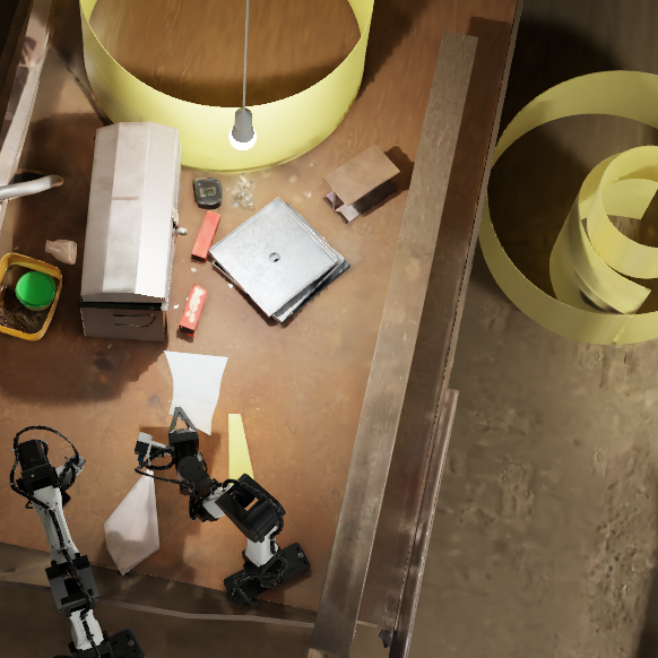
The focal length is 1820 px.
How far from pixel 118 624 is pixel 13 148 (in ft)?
4.292

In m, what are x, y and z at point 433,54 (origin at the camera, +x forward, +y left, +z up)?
(4.814, -0.276, 0.724)

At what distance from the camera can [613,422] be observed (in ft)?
17.090

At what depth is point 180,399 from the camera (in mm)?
4211

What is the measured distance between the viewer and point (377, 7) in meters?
4.860

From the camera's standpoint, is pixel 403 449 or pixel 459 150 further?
pixel 459 150

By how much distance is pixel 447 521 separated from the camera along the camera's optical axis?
5.061m

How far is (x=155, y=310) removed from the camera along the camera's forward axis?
4.270m

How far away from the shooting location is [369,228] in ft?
15.108

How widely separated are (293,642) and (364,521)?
0.819 meters

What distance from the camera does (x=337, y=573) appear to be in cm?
415.7

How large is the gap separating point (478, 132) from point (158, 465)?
3.999 feet

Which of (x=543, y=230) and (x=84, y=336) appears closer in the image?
(x=84, y=336)

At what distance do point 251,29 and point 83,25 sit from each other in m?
0.499

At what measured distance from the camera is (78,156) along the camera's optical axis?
15.200 ft

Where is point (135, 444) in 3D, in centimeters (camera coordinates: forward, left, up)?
(434.5, 46.3, -27.7)

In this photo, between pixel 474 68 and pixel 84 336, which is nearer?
pixel 84 336

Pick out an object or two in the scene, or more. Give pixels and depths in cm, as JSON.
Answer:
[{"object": "rusty girder offcut", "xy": [361, 181], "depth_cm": 454.4}, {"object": "metal tool box", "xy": [139, 273], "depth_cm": 421.1}, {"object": "pinkish-grey offcut", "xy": [136, 526], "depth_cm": 426.5}, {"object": "yellow nail container", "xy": [9, 277], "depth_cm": 447.5}, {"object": "silver metal plate", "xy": [277, 291], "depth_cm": 449.1}, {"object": "white curved sheet", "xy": [193, 380], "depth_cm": 423.2}]
